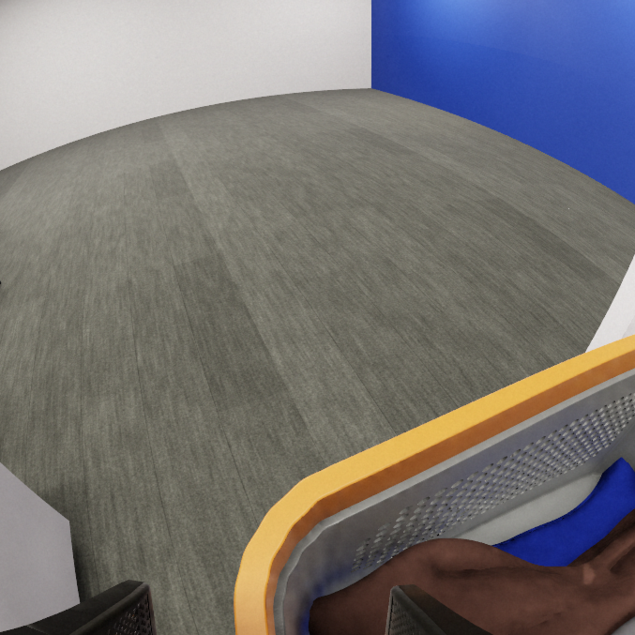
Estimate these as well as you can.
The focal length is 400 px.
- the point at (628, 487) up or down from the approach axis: down
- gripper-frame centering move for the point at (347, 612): 1.2 inches to the right, then 2.2 inches down
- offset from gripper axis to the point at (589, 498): 10.9 inches to the right, then 2.4 inches down
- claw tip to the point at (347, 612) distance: 4.2 inches
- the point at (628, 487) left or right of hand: right
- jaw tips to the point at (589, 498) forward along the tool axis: 8.1 inches
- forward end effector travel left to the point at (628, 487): 7.1 inches
